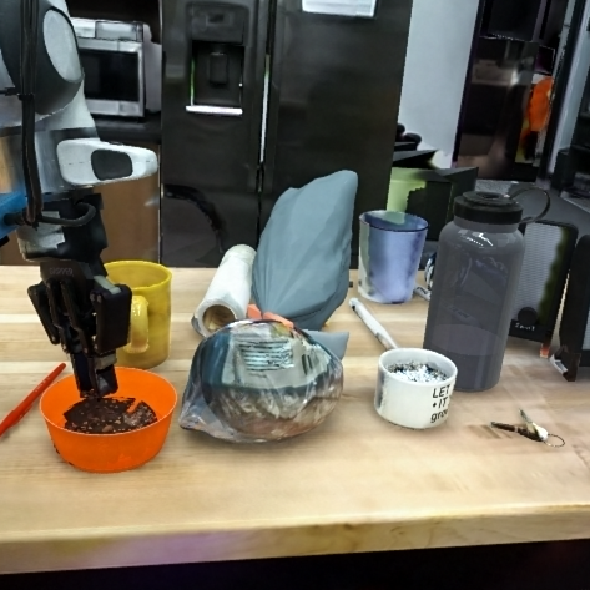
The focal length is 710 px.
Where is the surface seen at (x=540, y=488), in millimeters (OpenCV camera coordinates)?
(223, 176, 641)

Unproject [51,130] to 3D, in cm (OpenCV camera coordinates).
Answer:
(-18.7, -12.6, 55.7)

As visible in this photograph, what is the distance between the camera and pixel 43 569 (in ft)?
1.813

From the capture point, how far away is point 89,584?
0.585 metres

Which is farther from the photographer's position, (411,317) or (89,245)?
(411,317)

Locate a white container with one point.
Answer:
(415, 374)

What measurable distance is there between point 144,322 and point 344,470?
0.822 feet

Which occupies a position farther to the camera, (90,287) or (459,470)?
(459,470)

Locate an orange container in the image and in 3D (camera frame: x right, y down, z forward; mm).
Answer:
(154, 386), at (-136, 89, 688)

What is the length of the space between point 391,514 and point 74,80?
0.419 meters

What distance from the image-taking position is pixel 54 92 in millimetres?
493

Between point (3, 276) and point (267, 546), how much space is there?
635mm

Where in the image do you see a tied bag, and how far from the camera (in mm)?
[281, 377], 621 mm

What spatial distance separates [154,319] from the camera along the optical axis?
0.772m

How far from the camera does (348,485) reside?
0.625m

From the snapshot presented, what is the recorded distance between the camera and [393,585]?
0.640 m

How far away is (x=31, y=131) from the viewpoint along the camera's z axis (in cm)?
41.6

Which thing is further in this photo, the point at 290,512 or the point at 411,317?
the point at 411,317

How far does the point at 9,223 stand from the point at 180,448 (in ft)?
0.882

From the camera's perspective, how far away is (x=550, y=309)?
0.878 metres

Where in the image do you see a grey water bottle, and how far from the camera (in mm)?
[459, 329], 770 mm
